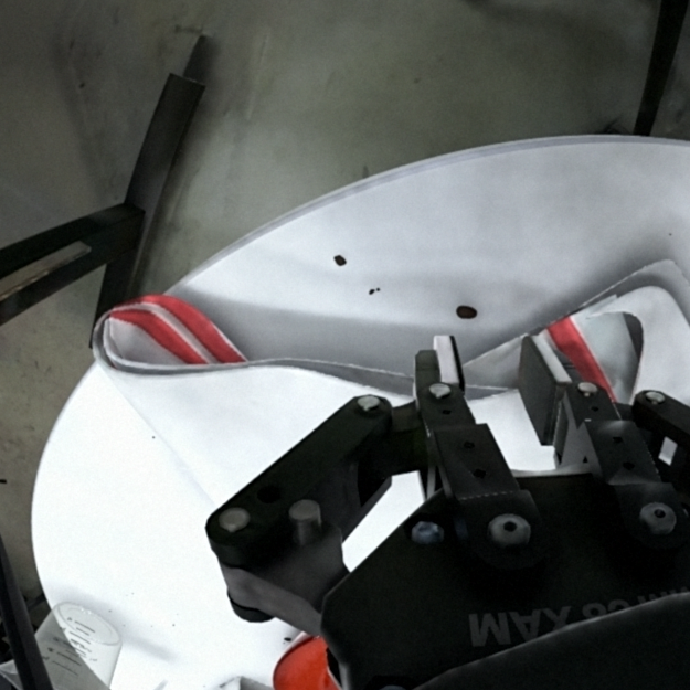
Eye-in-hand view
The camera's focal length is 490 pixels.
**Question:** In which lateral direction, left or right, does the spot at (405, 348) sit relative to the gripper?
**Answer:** Left.

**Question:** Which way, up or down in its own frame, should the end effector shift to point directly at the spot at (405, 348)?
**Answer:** Down.

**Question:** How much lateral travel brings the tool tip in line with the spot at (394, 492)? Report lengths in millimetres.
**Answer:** Left 31 mm.

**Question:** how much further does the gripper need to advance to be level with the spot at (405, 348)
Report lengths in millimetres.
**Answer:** 43 mm.

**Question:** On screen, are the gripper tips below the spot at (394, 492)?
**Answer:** No.

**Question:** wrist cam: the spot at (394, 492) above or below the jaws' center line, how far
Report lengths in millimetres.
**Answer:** Down 71 mm.

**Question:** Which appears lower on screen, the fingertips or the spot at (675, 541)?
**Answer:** The spot at (675, 541).

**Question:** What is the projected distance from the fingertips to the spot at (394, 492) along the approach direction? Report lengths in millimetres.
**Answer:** 11 mm.

